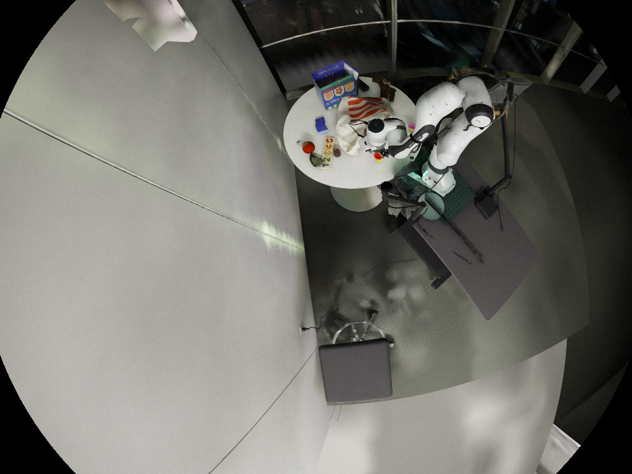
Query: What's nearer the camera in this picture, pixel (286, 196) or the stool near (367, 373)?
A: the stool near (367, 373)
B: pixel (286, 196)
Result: A
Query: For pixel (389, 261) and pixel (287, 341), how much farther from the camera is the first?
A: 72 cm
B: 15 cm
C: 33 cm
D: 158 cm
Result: A
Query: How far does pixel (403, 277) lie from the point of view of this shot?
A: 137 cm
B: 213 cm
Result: B
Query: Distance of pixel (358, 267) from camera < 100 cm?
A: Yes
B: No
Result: B
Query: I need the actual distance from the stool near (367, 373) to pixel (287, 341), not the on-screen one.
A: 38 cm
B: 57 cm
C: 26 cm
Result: B
